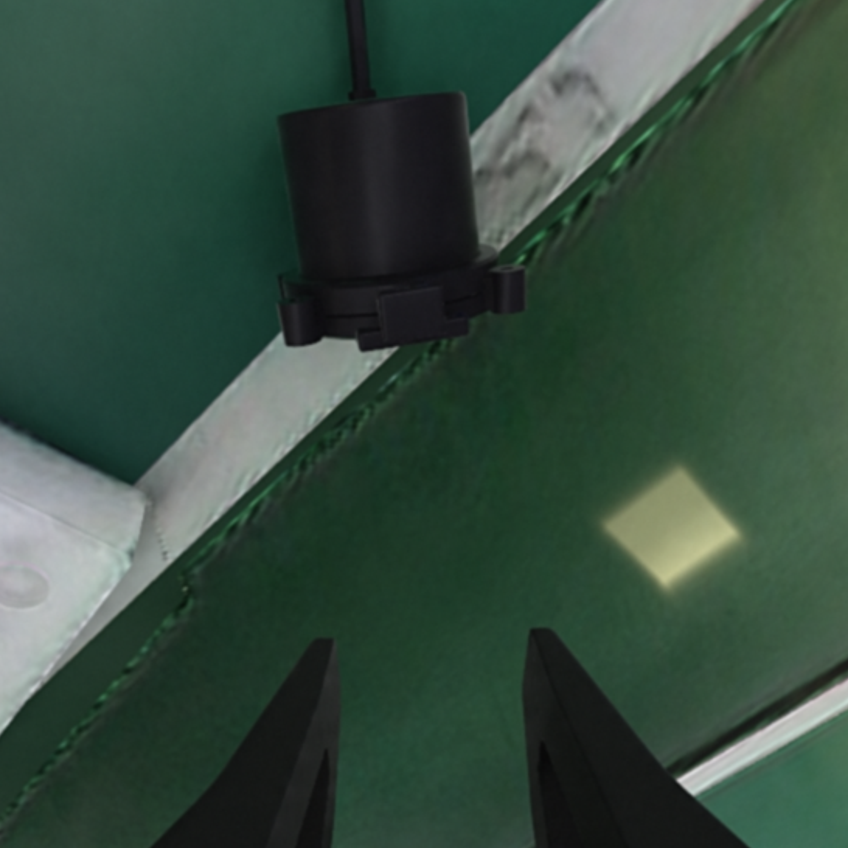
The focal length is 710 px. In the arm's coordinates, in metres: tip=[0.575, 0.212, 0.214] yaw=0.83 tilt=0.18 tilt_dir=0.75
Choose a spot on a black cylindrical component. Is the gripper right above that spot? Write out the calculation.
Black cylindrical component: pixel (418, 280)
Where the gripper would land: (349, 324)
Gap right in the picture ≈ 0.020 m
Gap up in the picture ≈ 0.012 m
Picture right, in the arm's axes = (cos(yaw), sin(yaw)) = (cos(0.83), sin(0.83)) = (0.675, 0.738)
Picture up, in the arm's axes = (-sin(yaw), cos(yaw)) = (-0.738, 0.675)
Move = gap right × picture right + gap up × picture up = 0.020 × (0.675, 0.738) + 0.012 × (-0.738, 0.675) = (0.005, 0.023) m
New position = tip + move = (0.575, 0.212) + (0.005, 0.023) = (0.580, 0.235) m
Distance to move = √(0.005² + 0.023²) = 0.024 m
Lined up (within 0.02 m)? 0.024 ≥ 0.02, so no
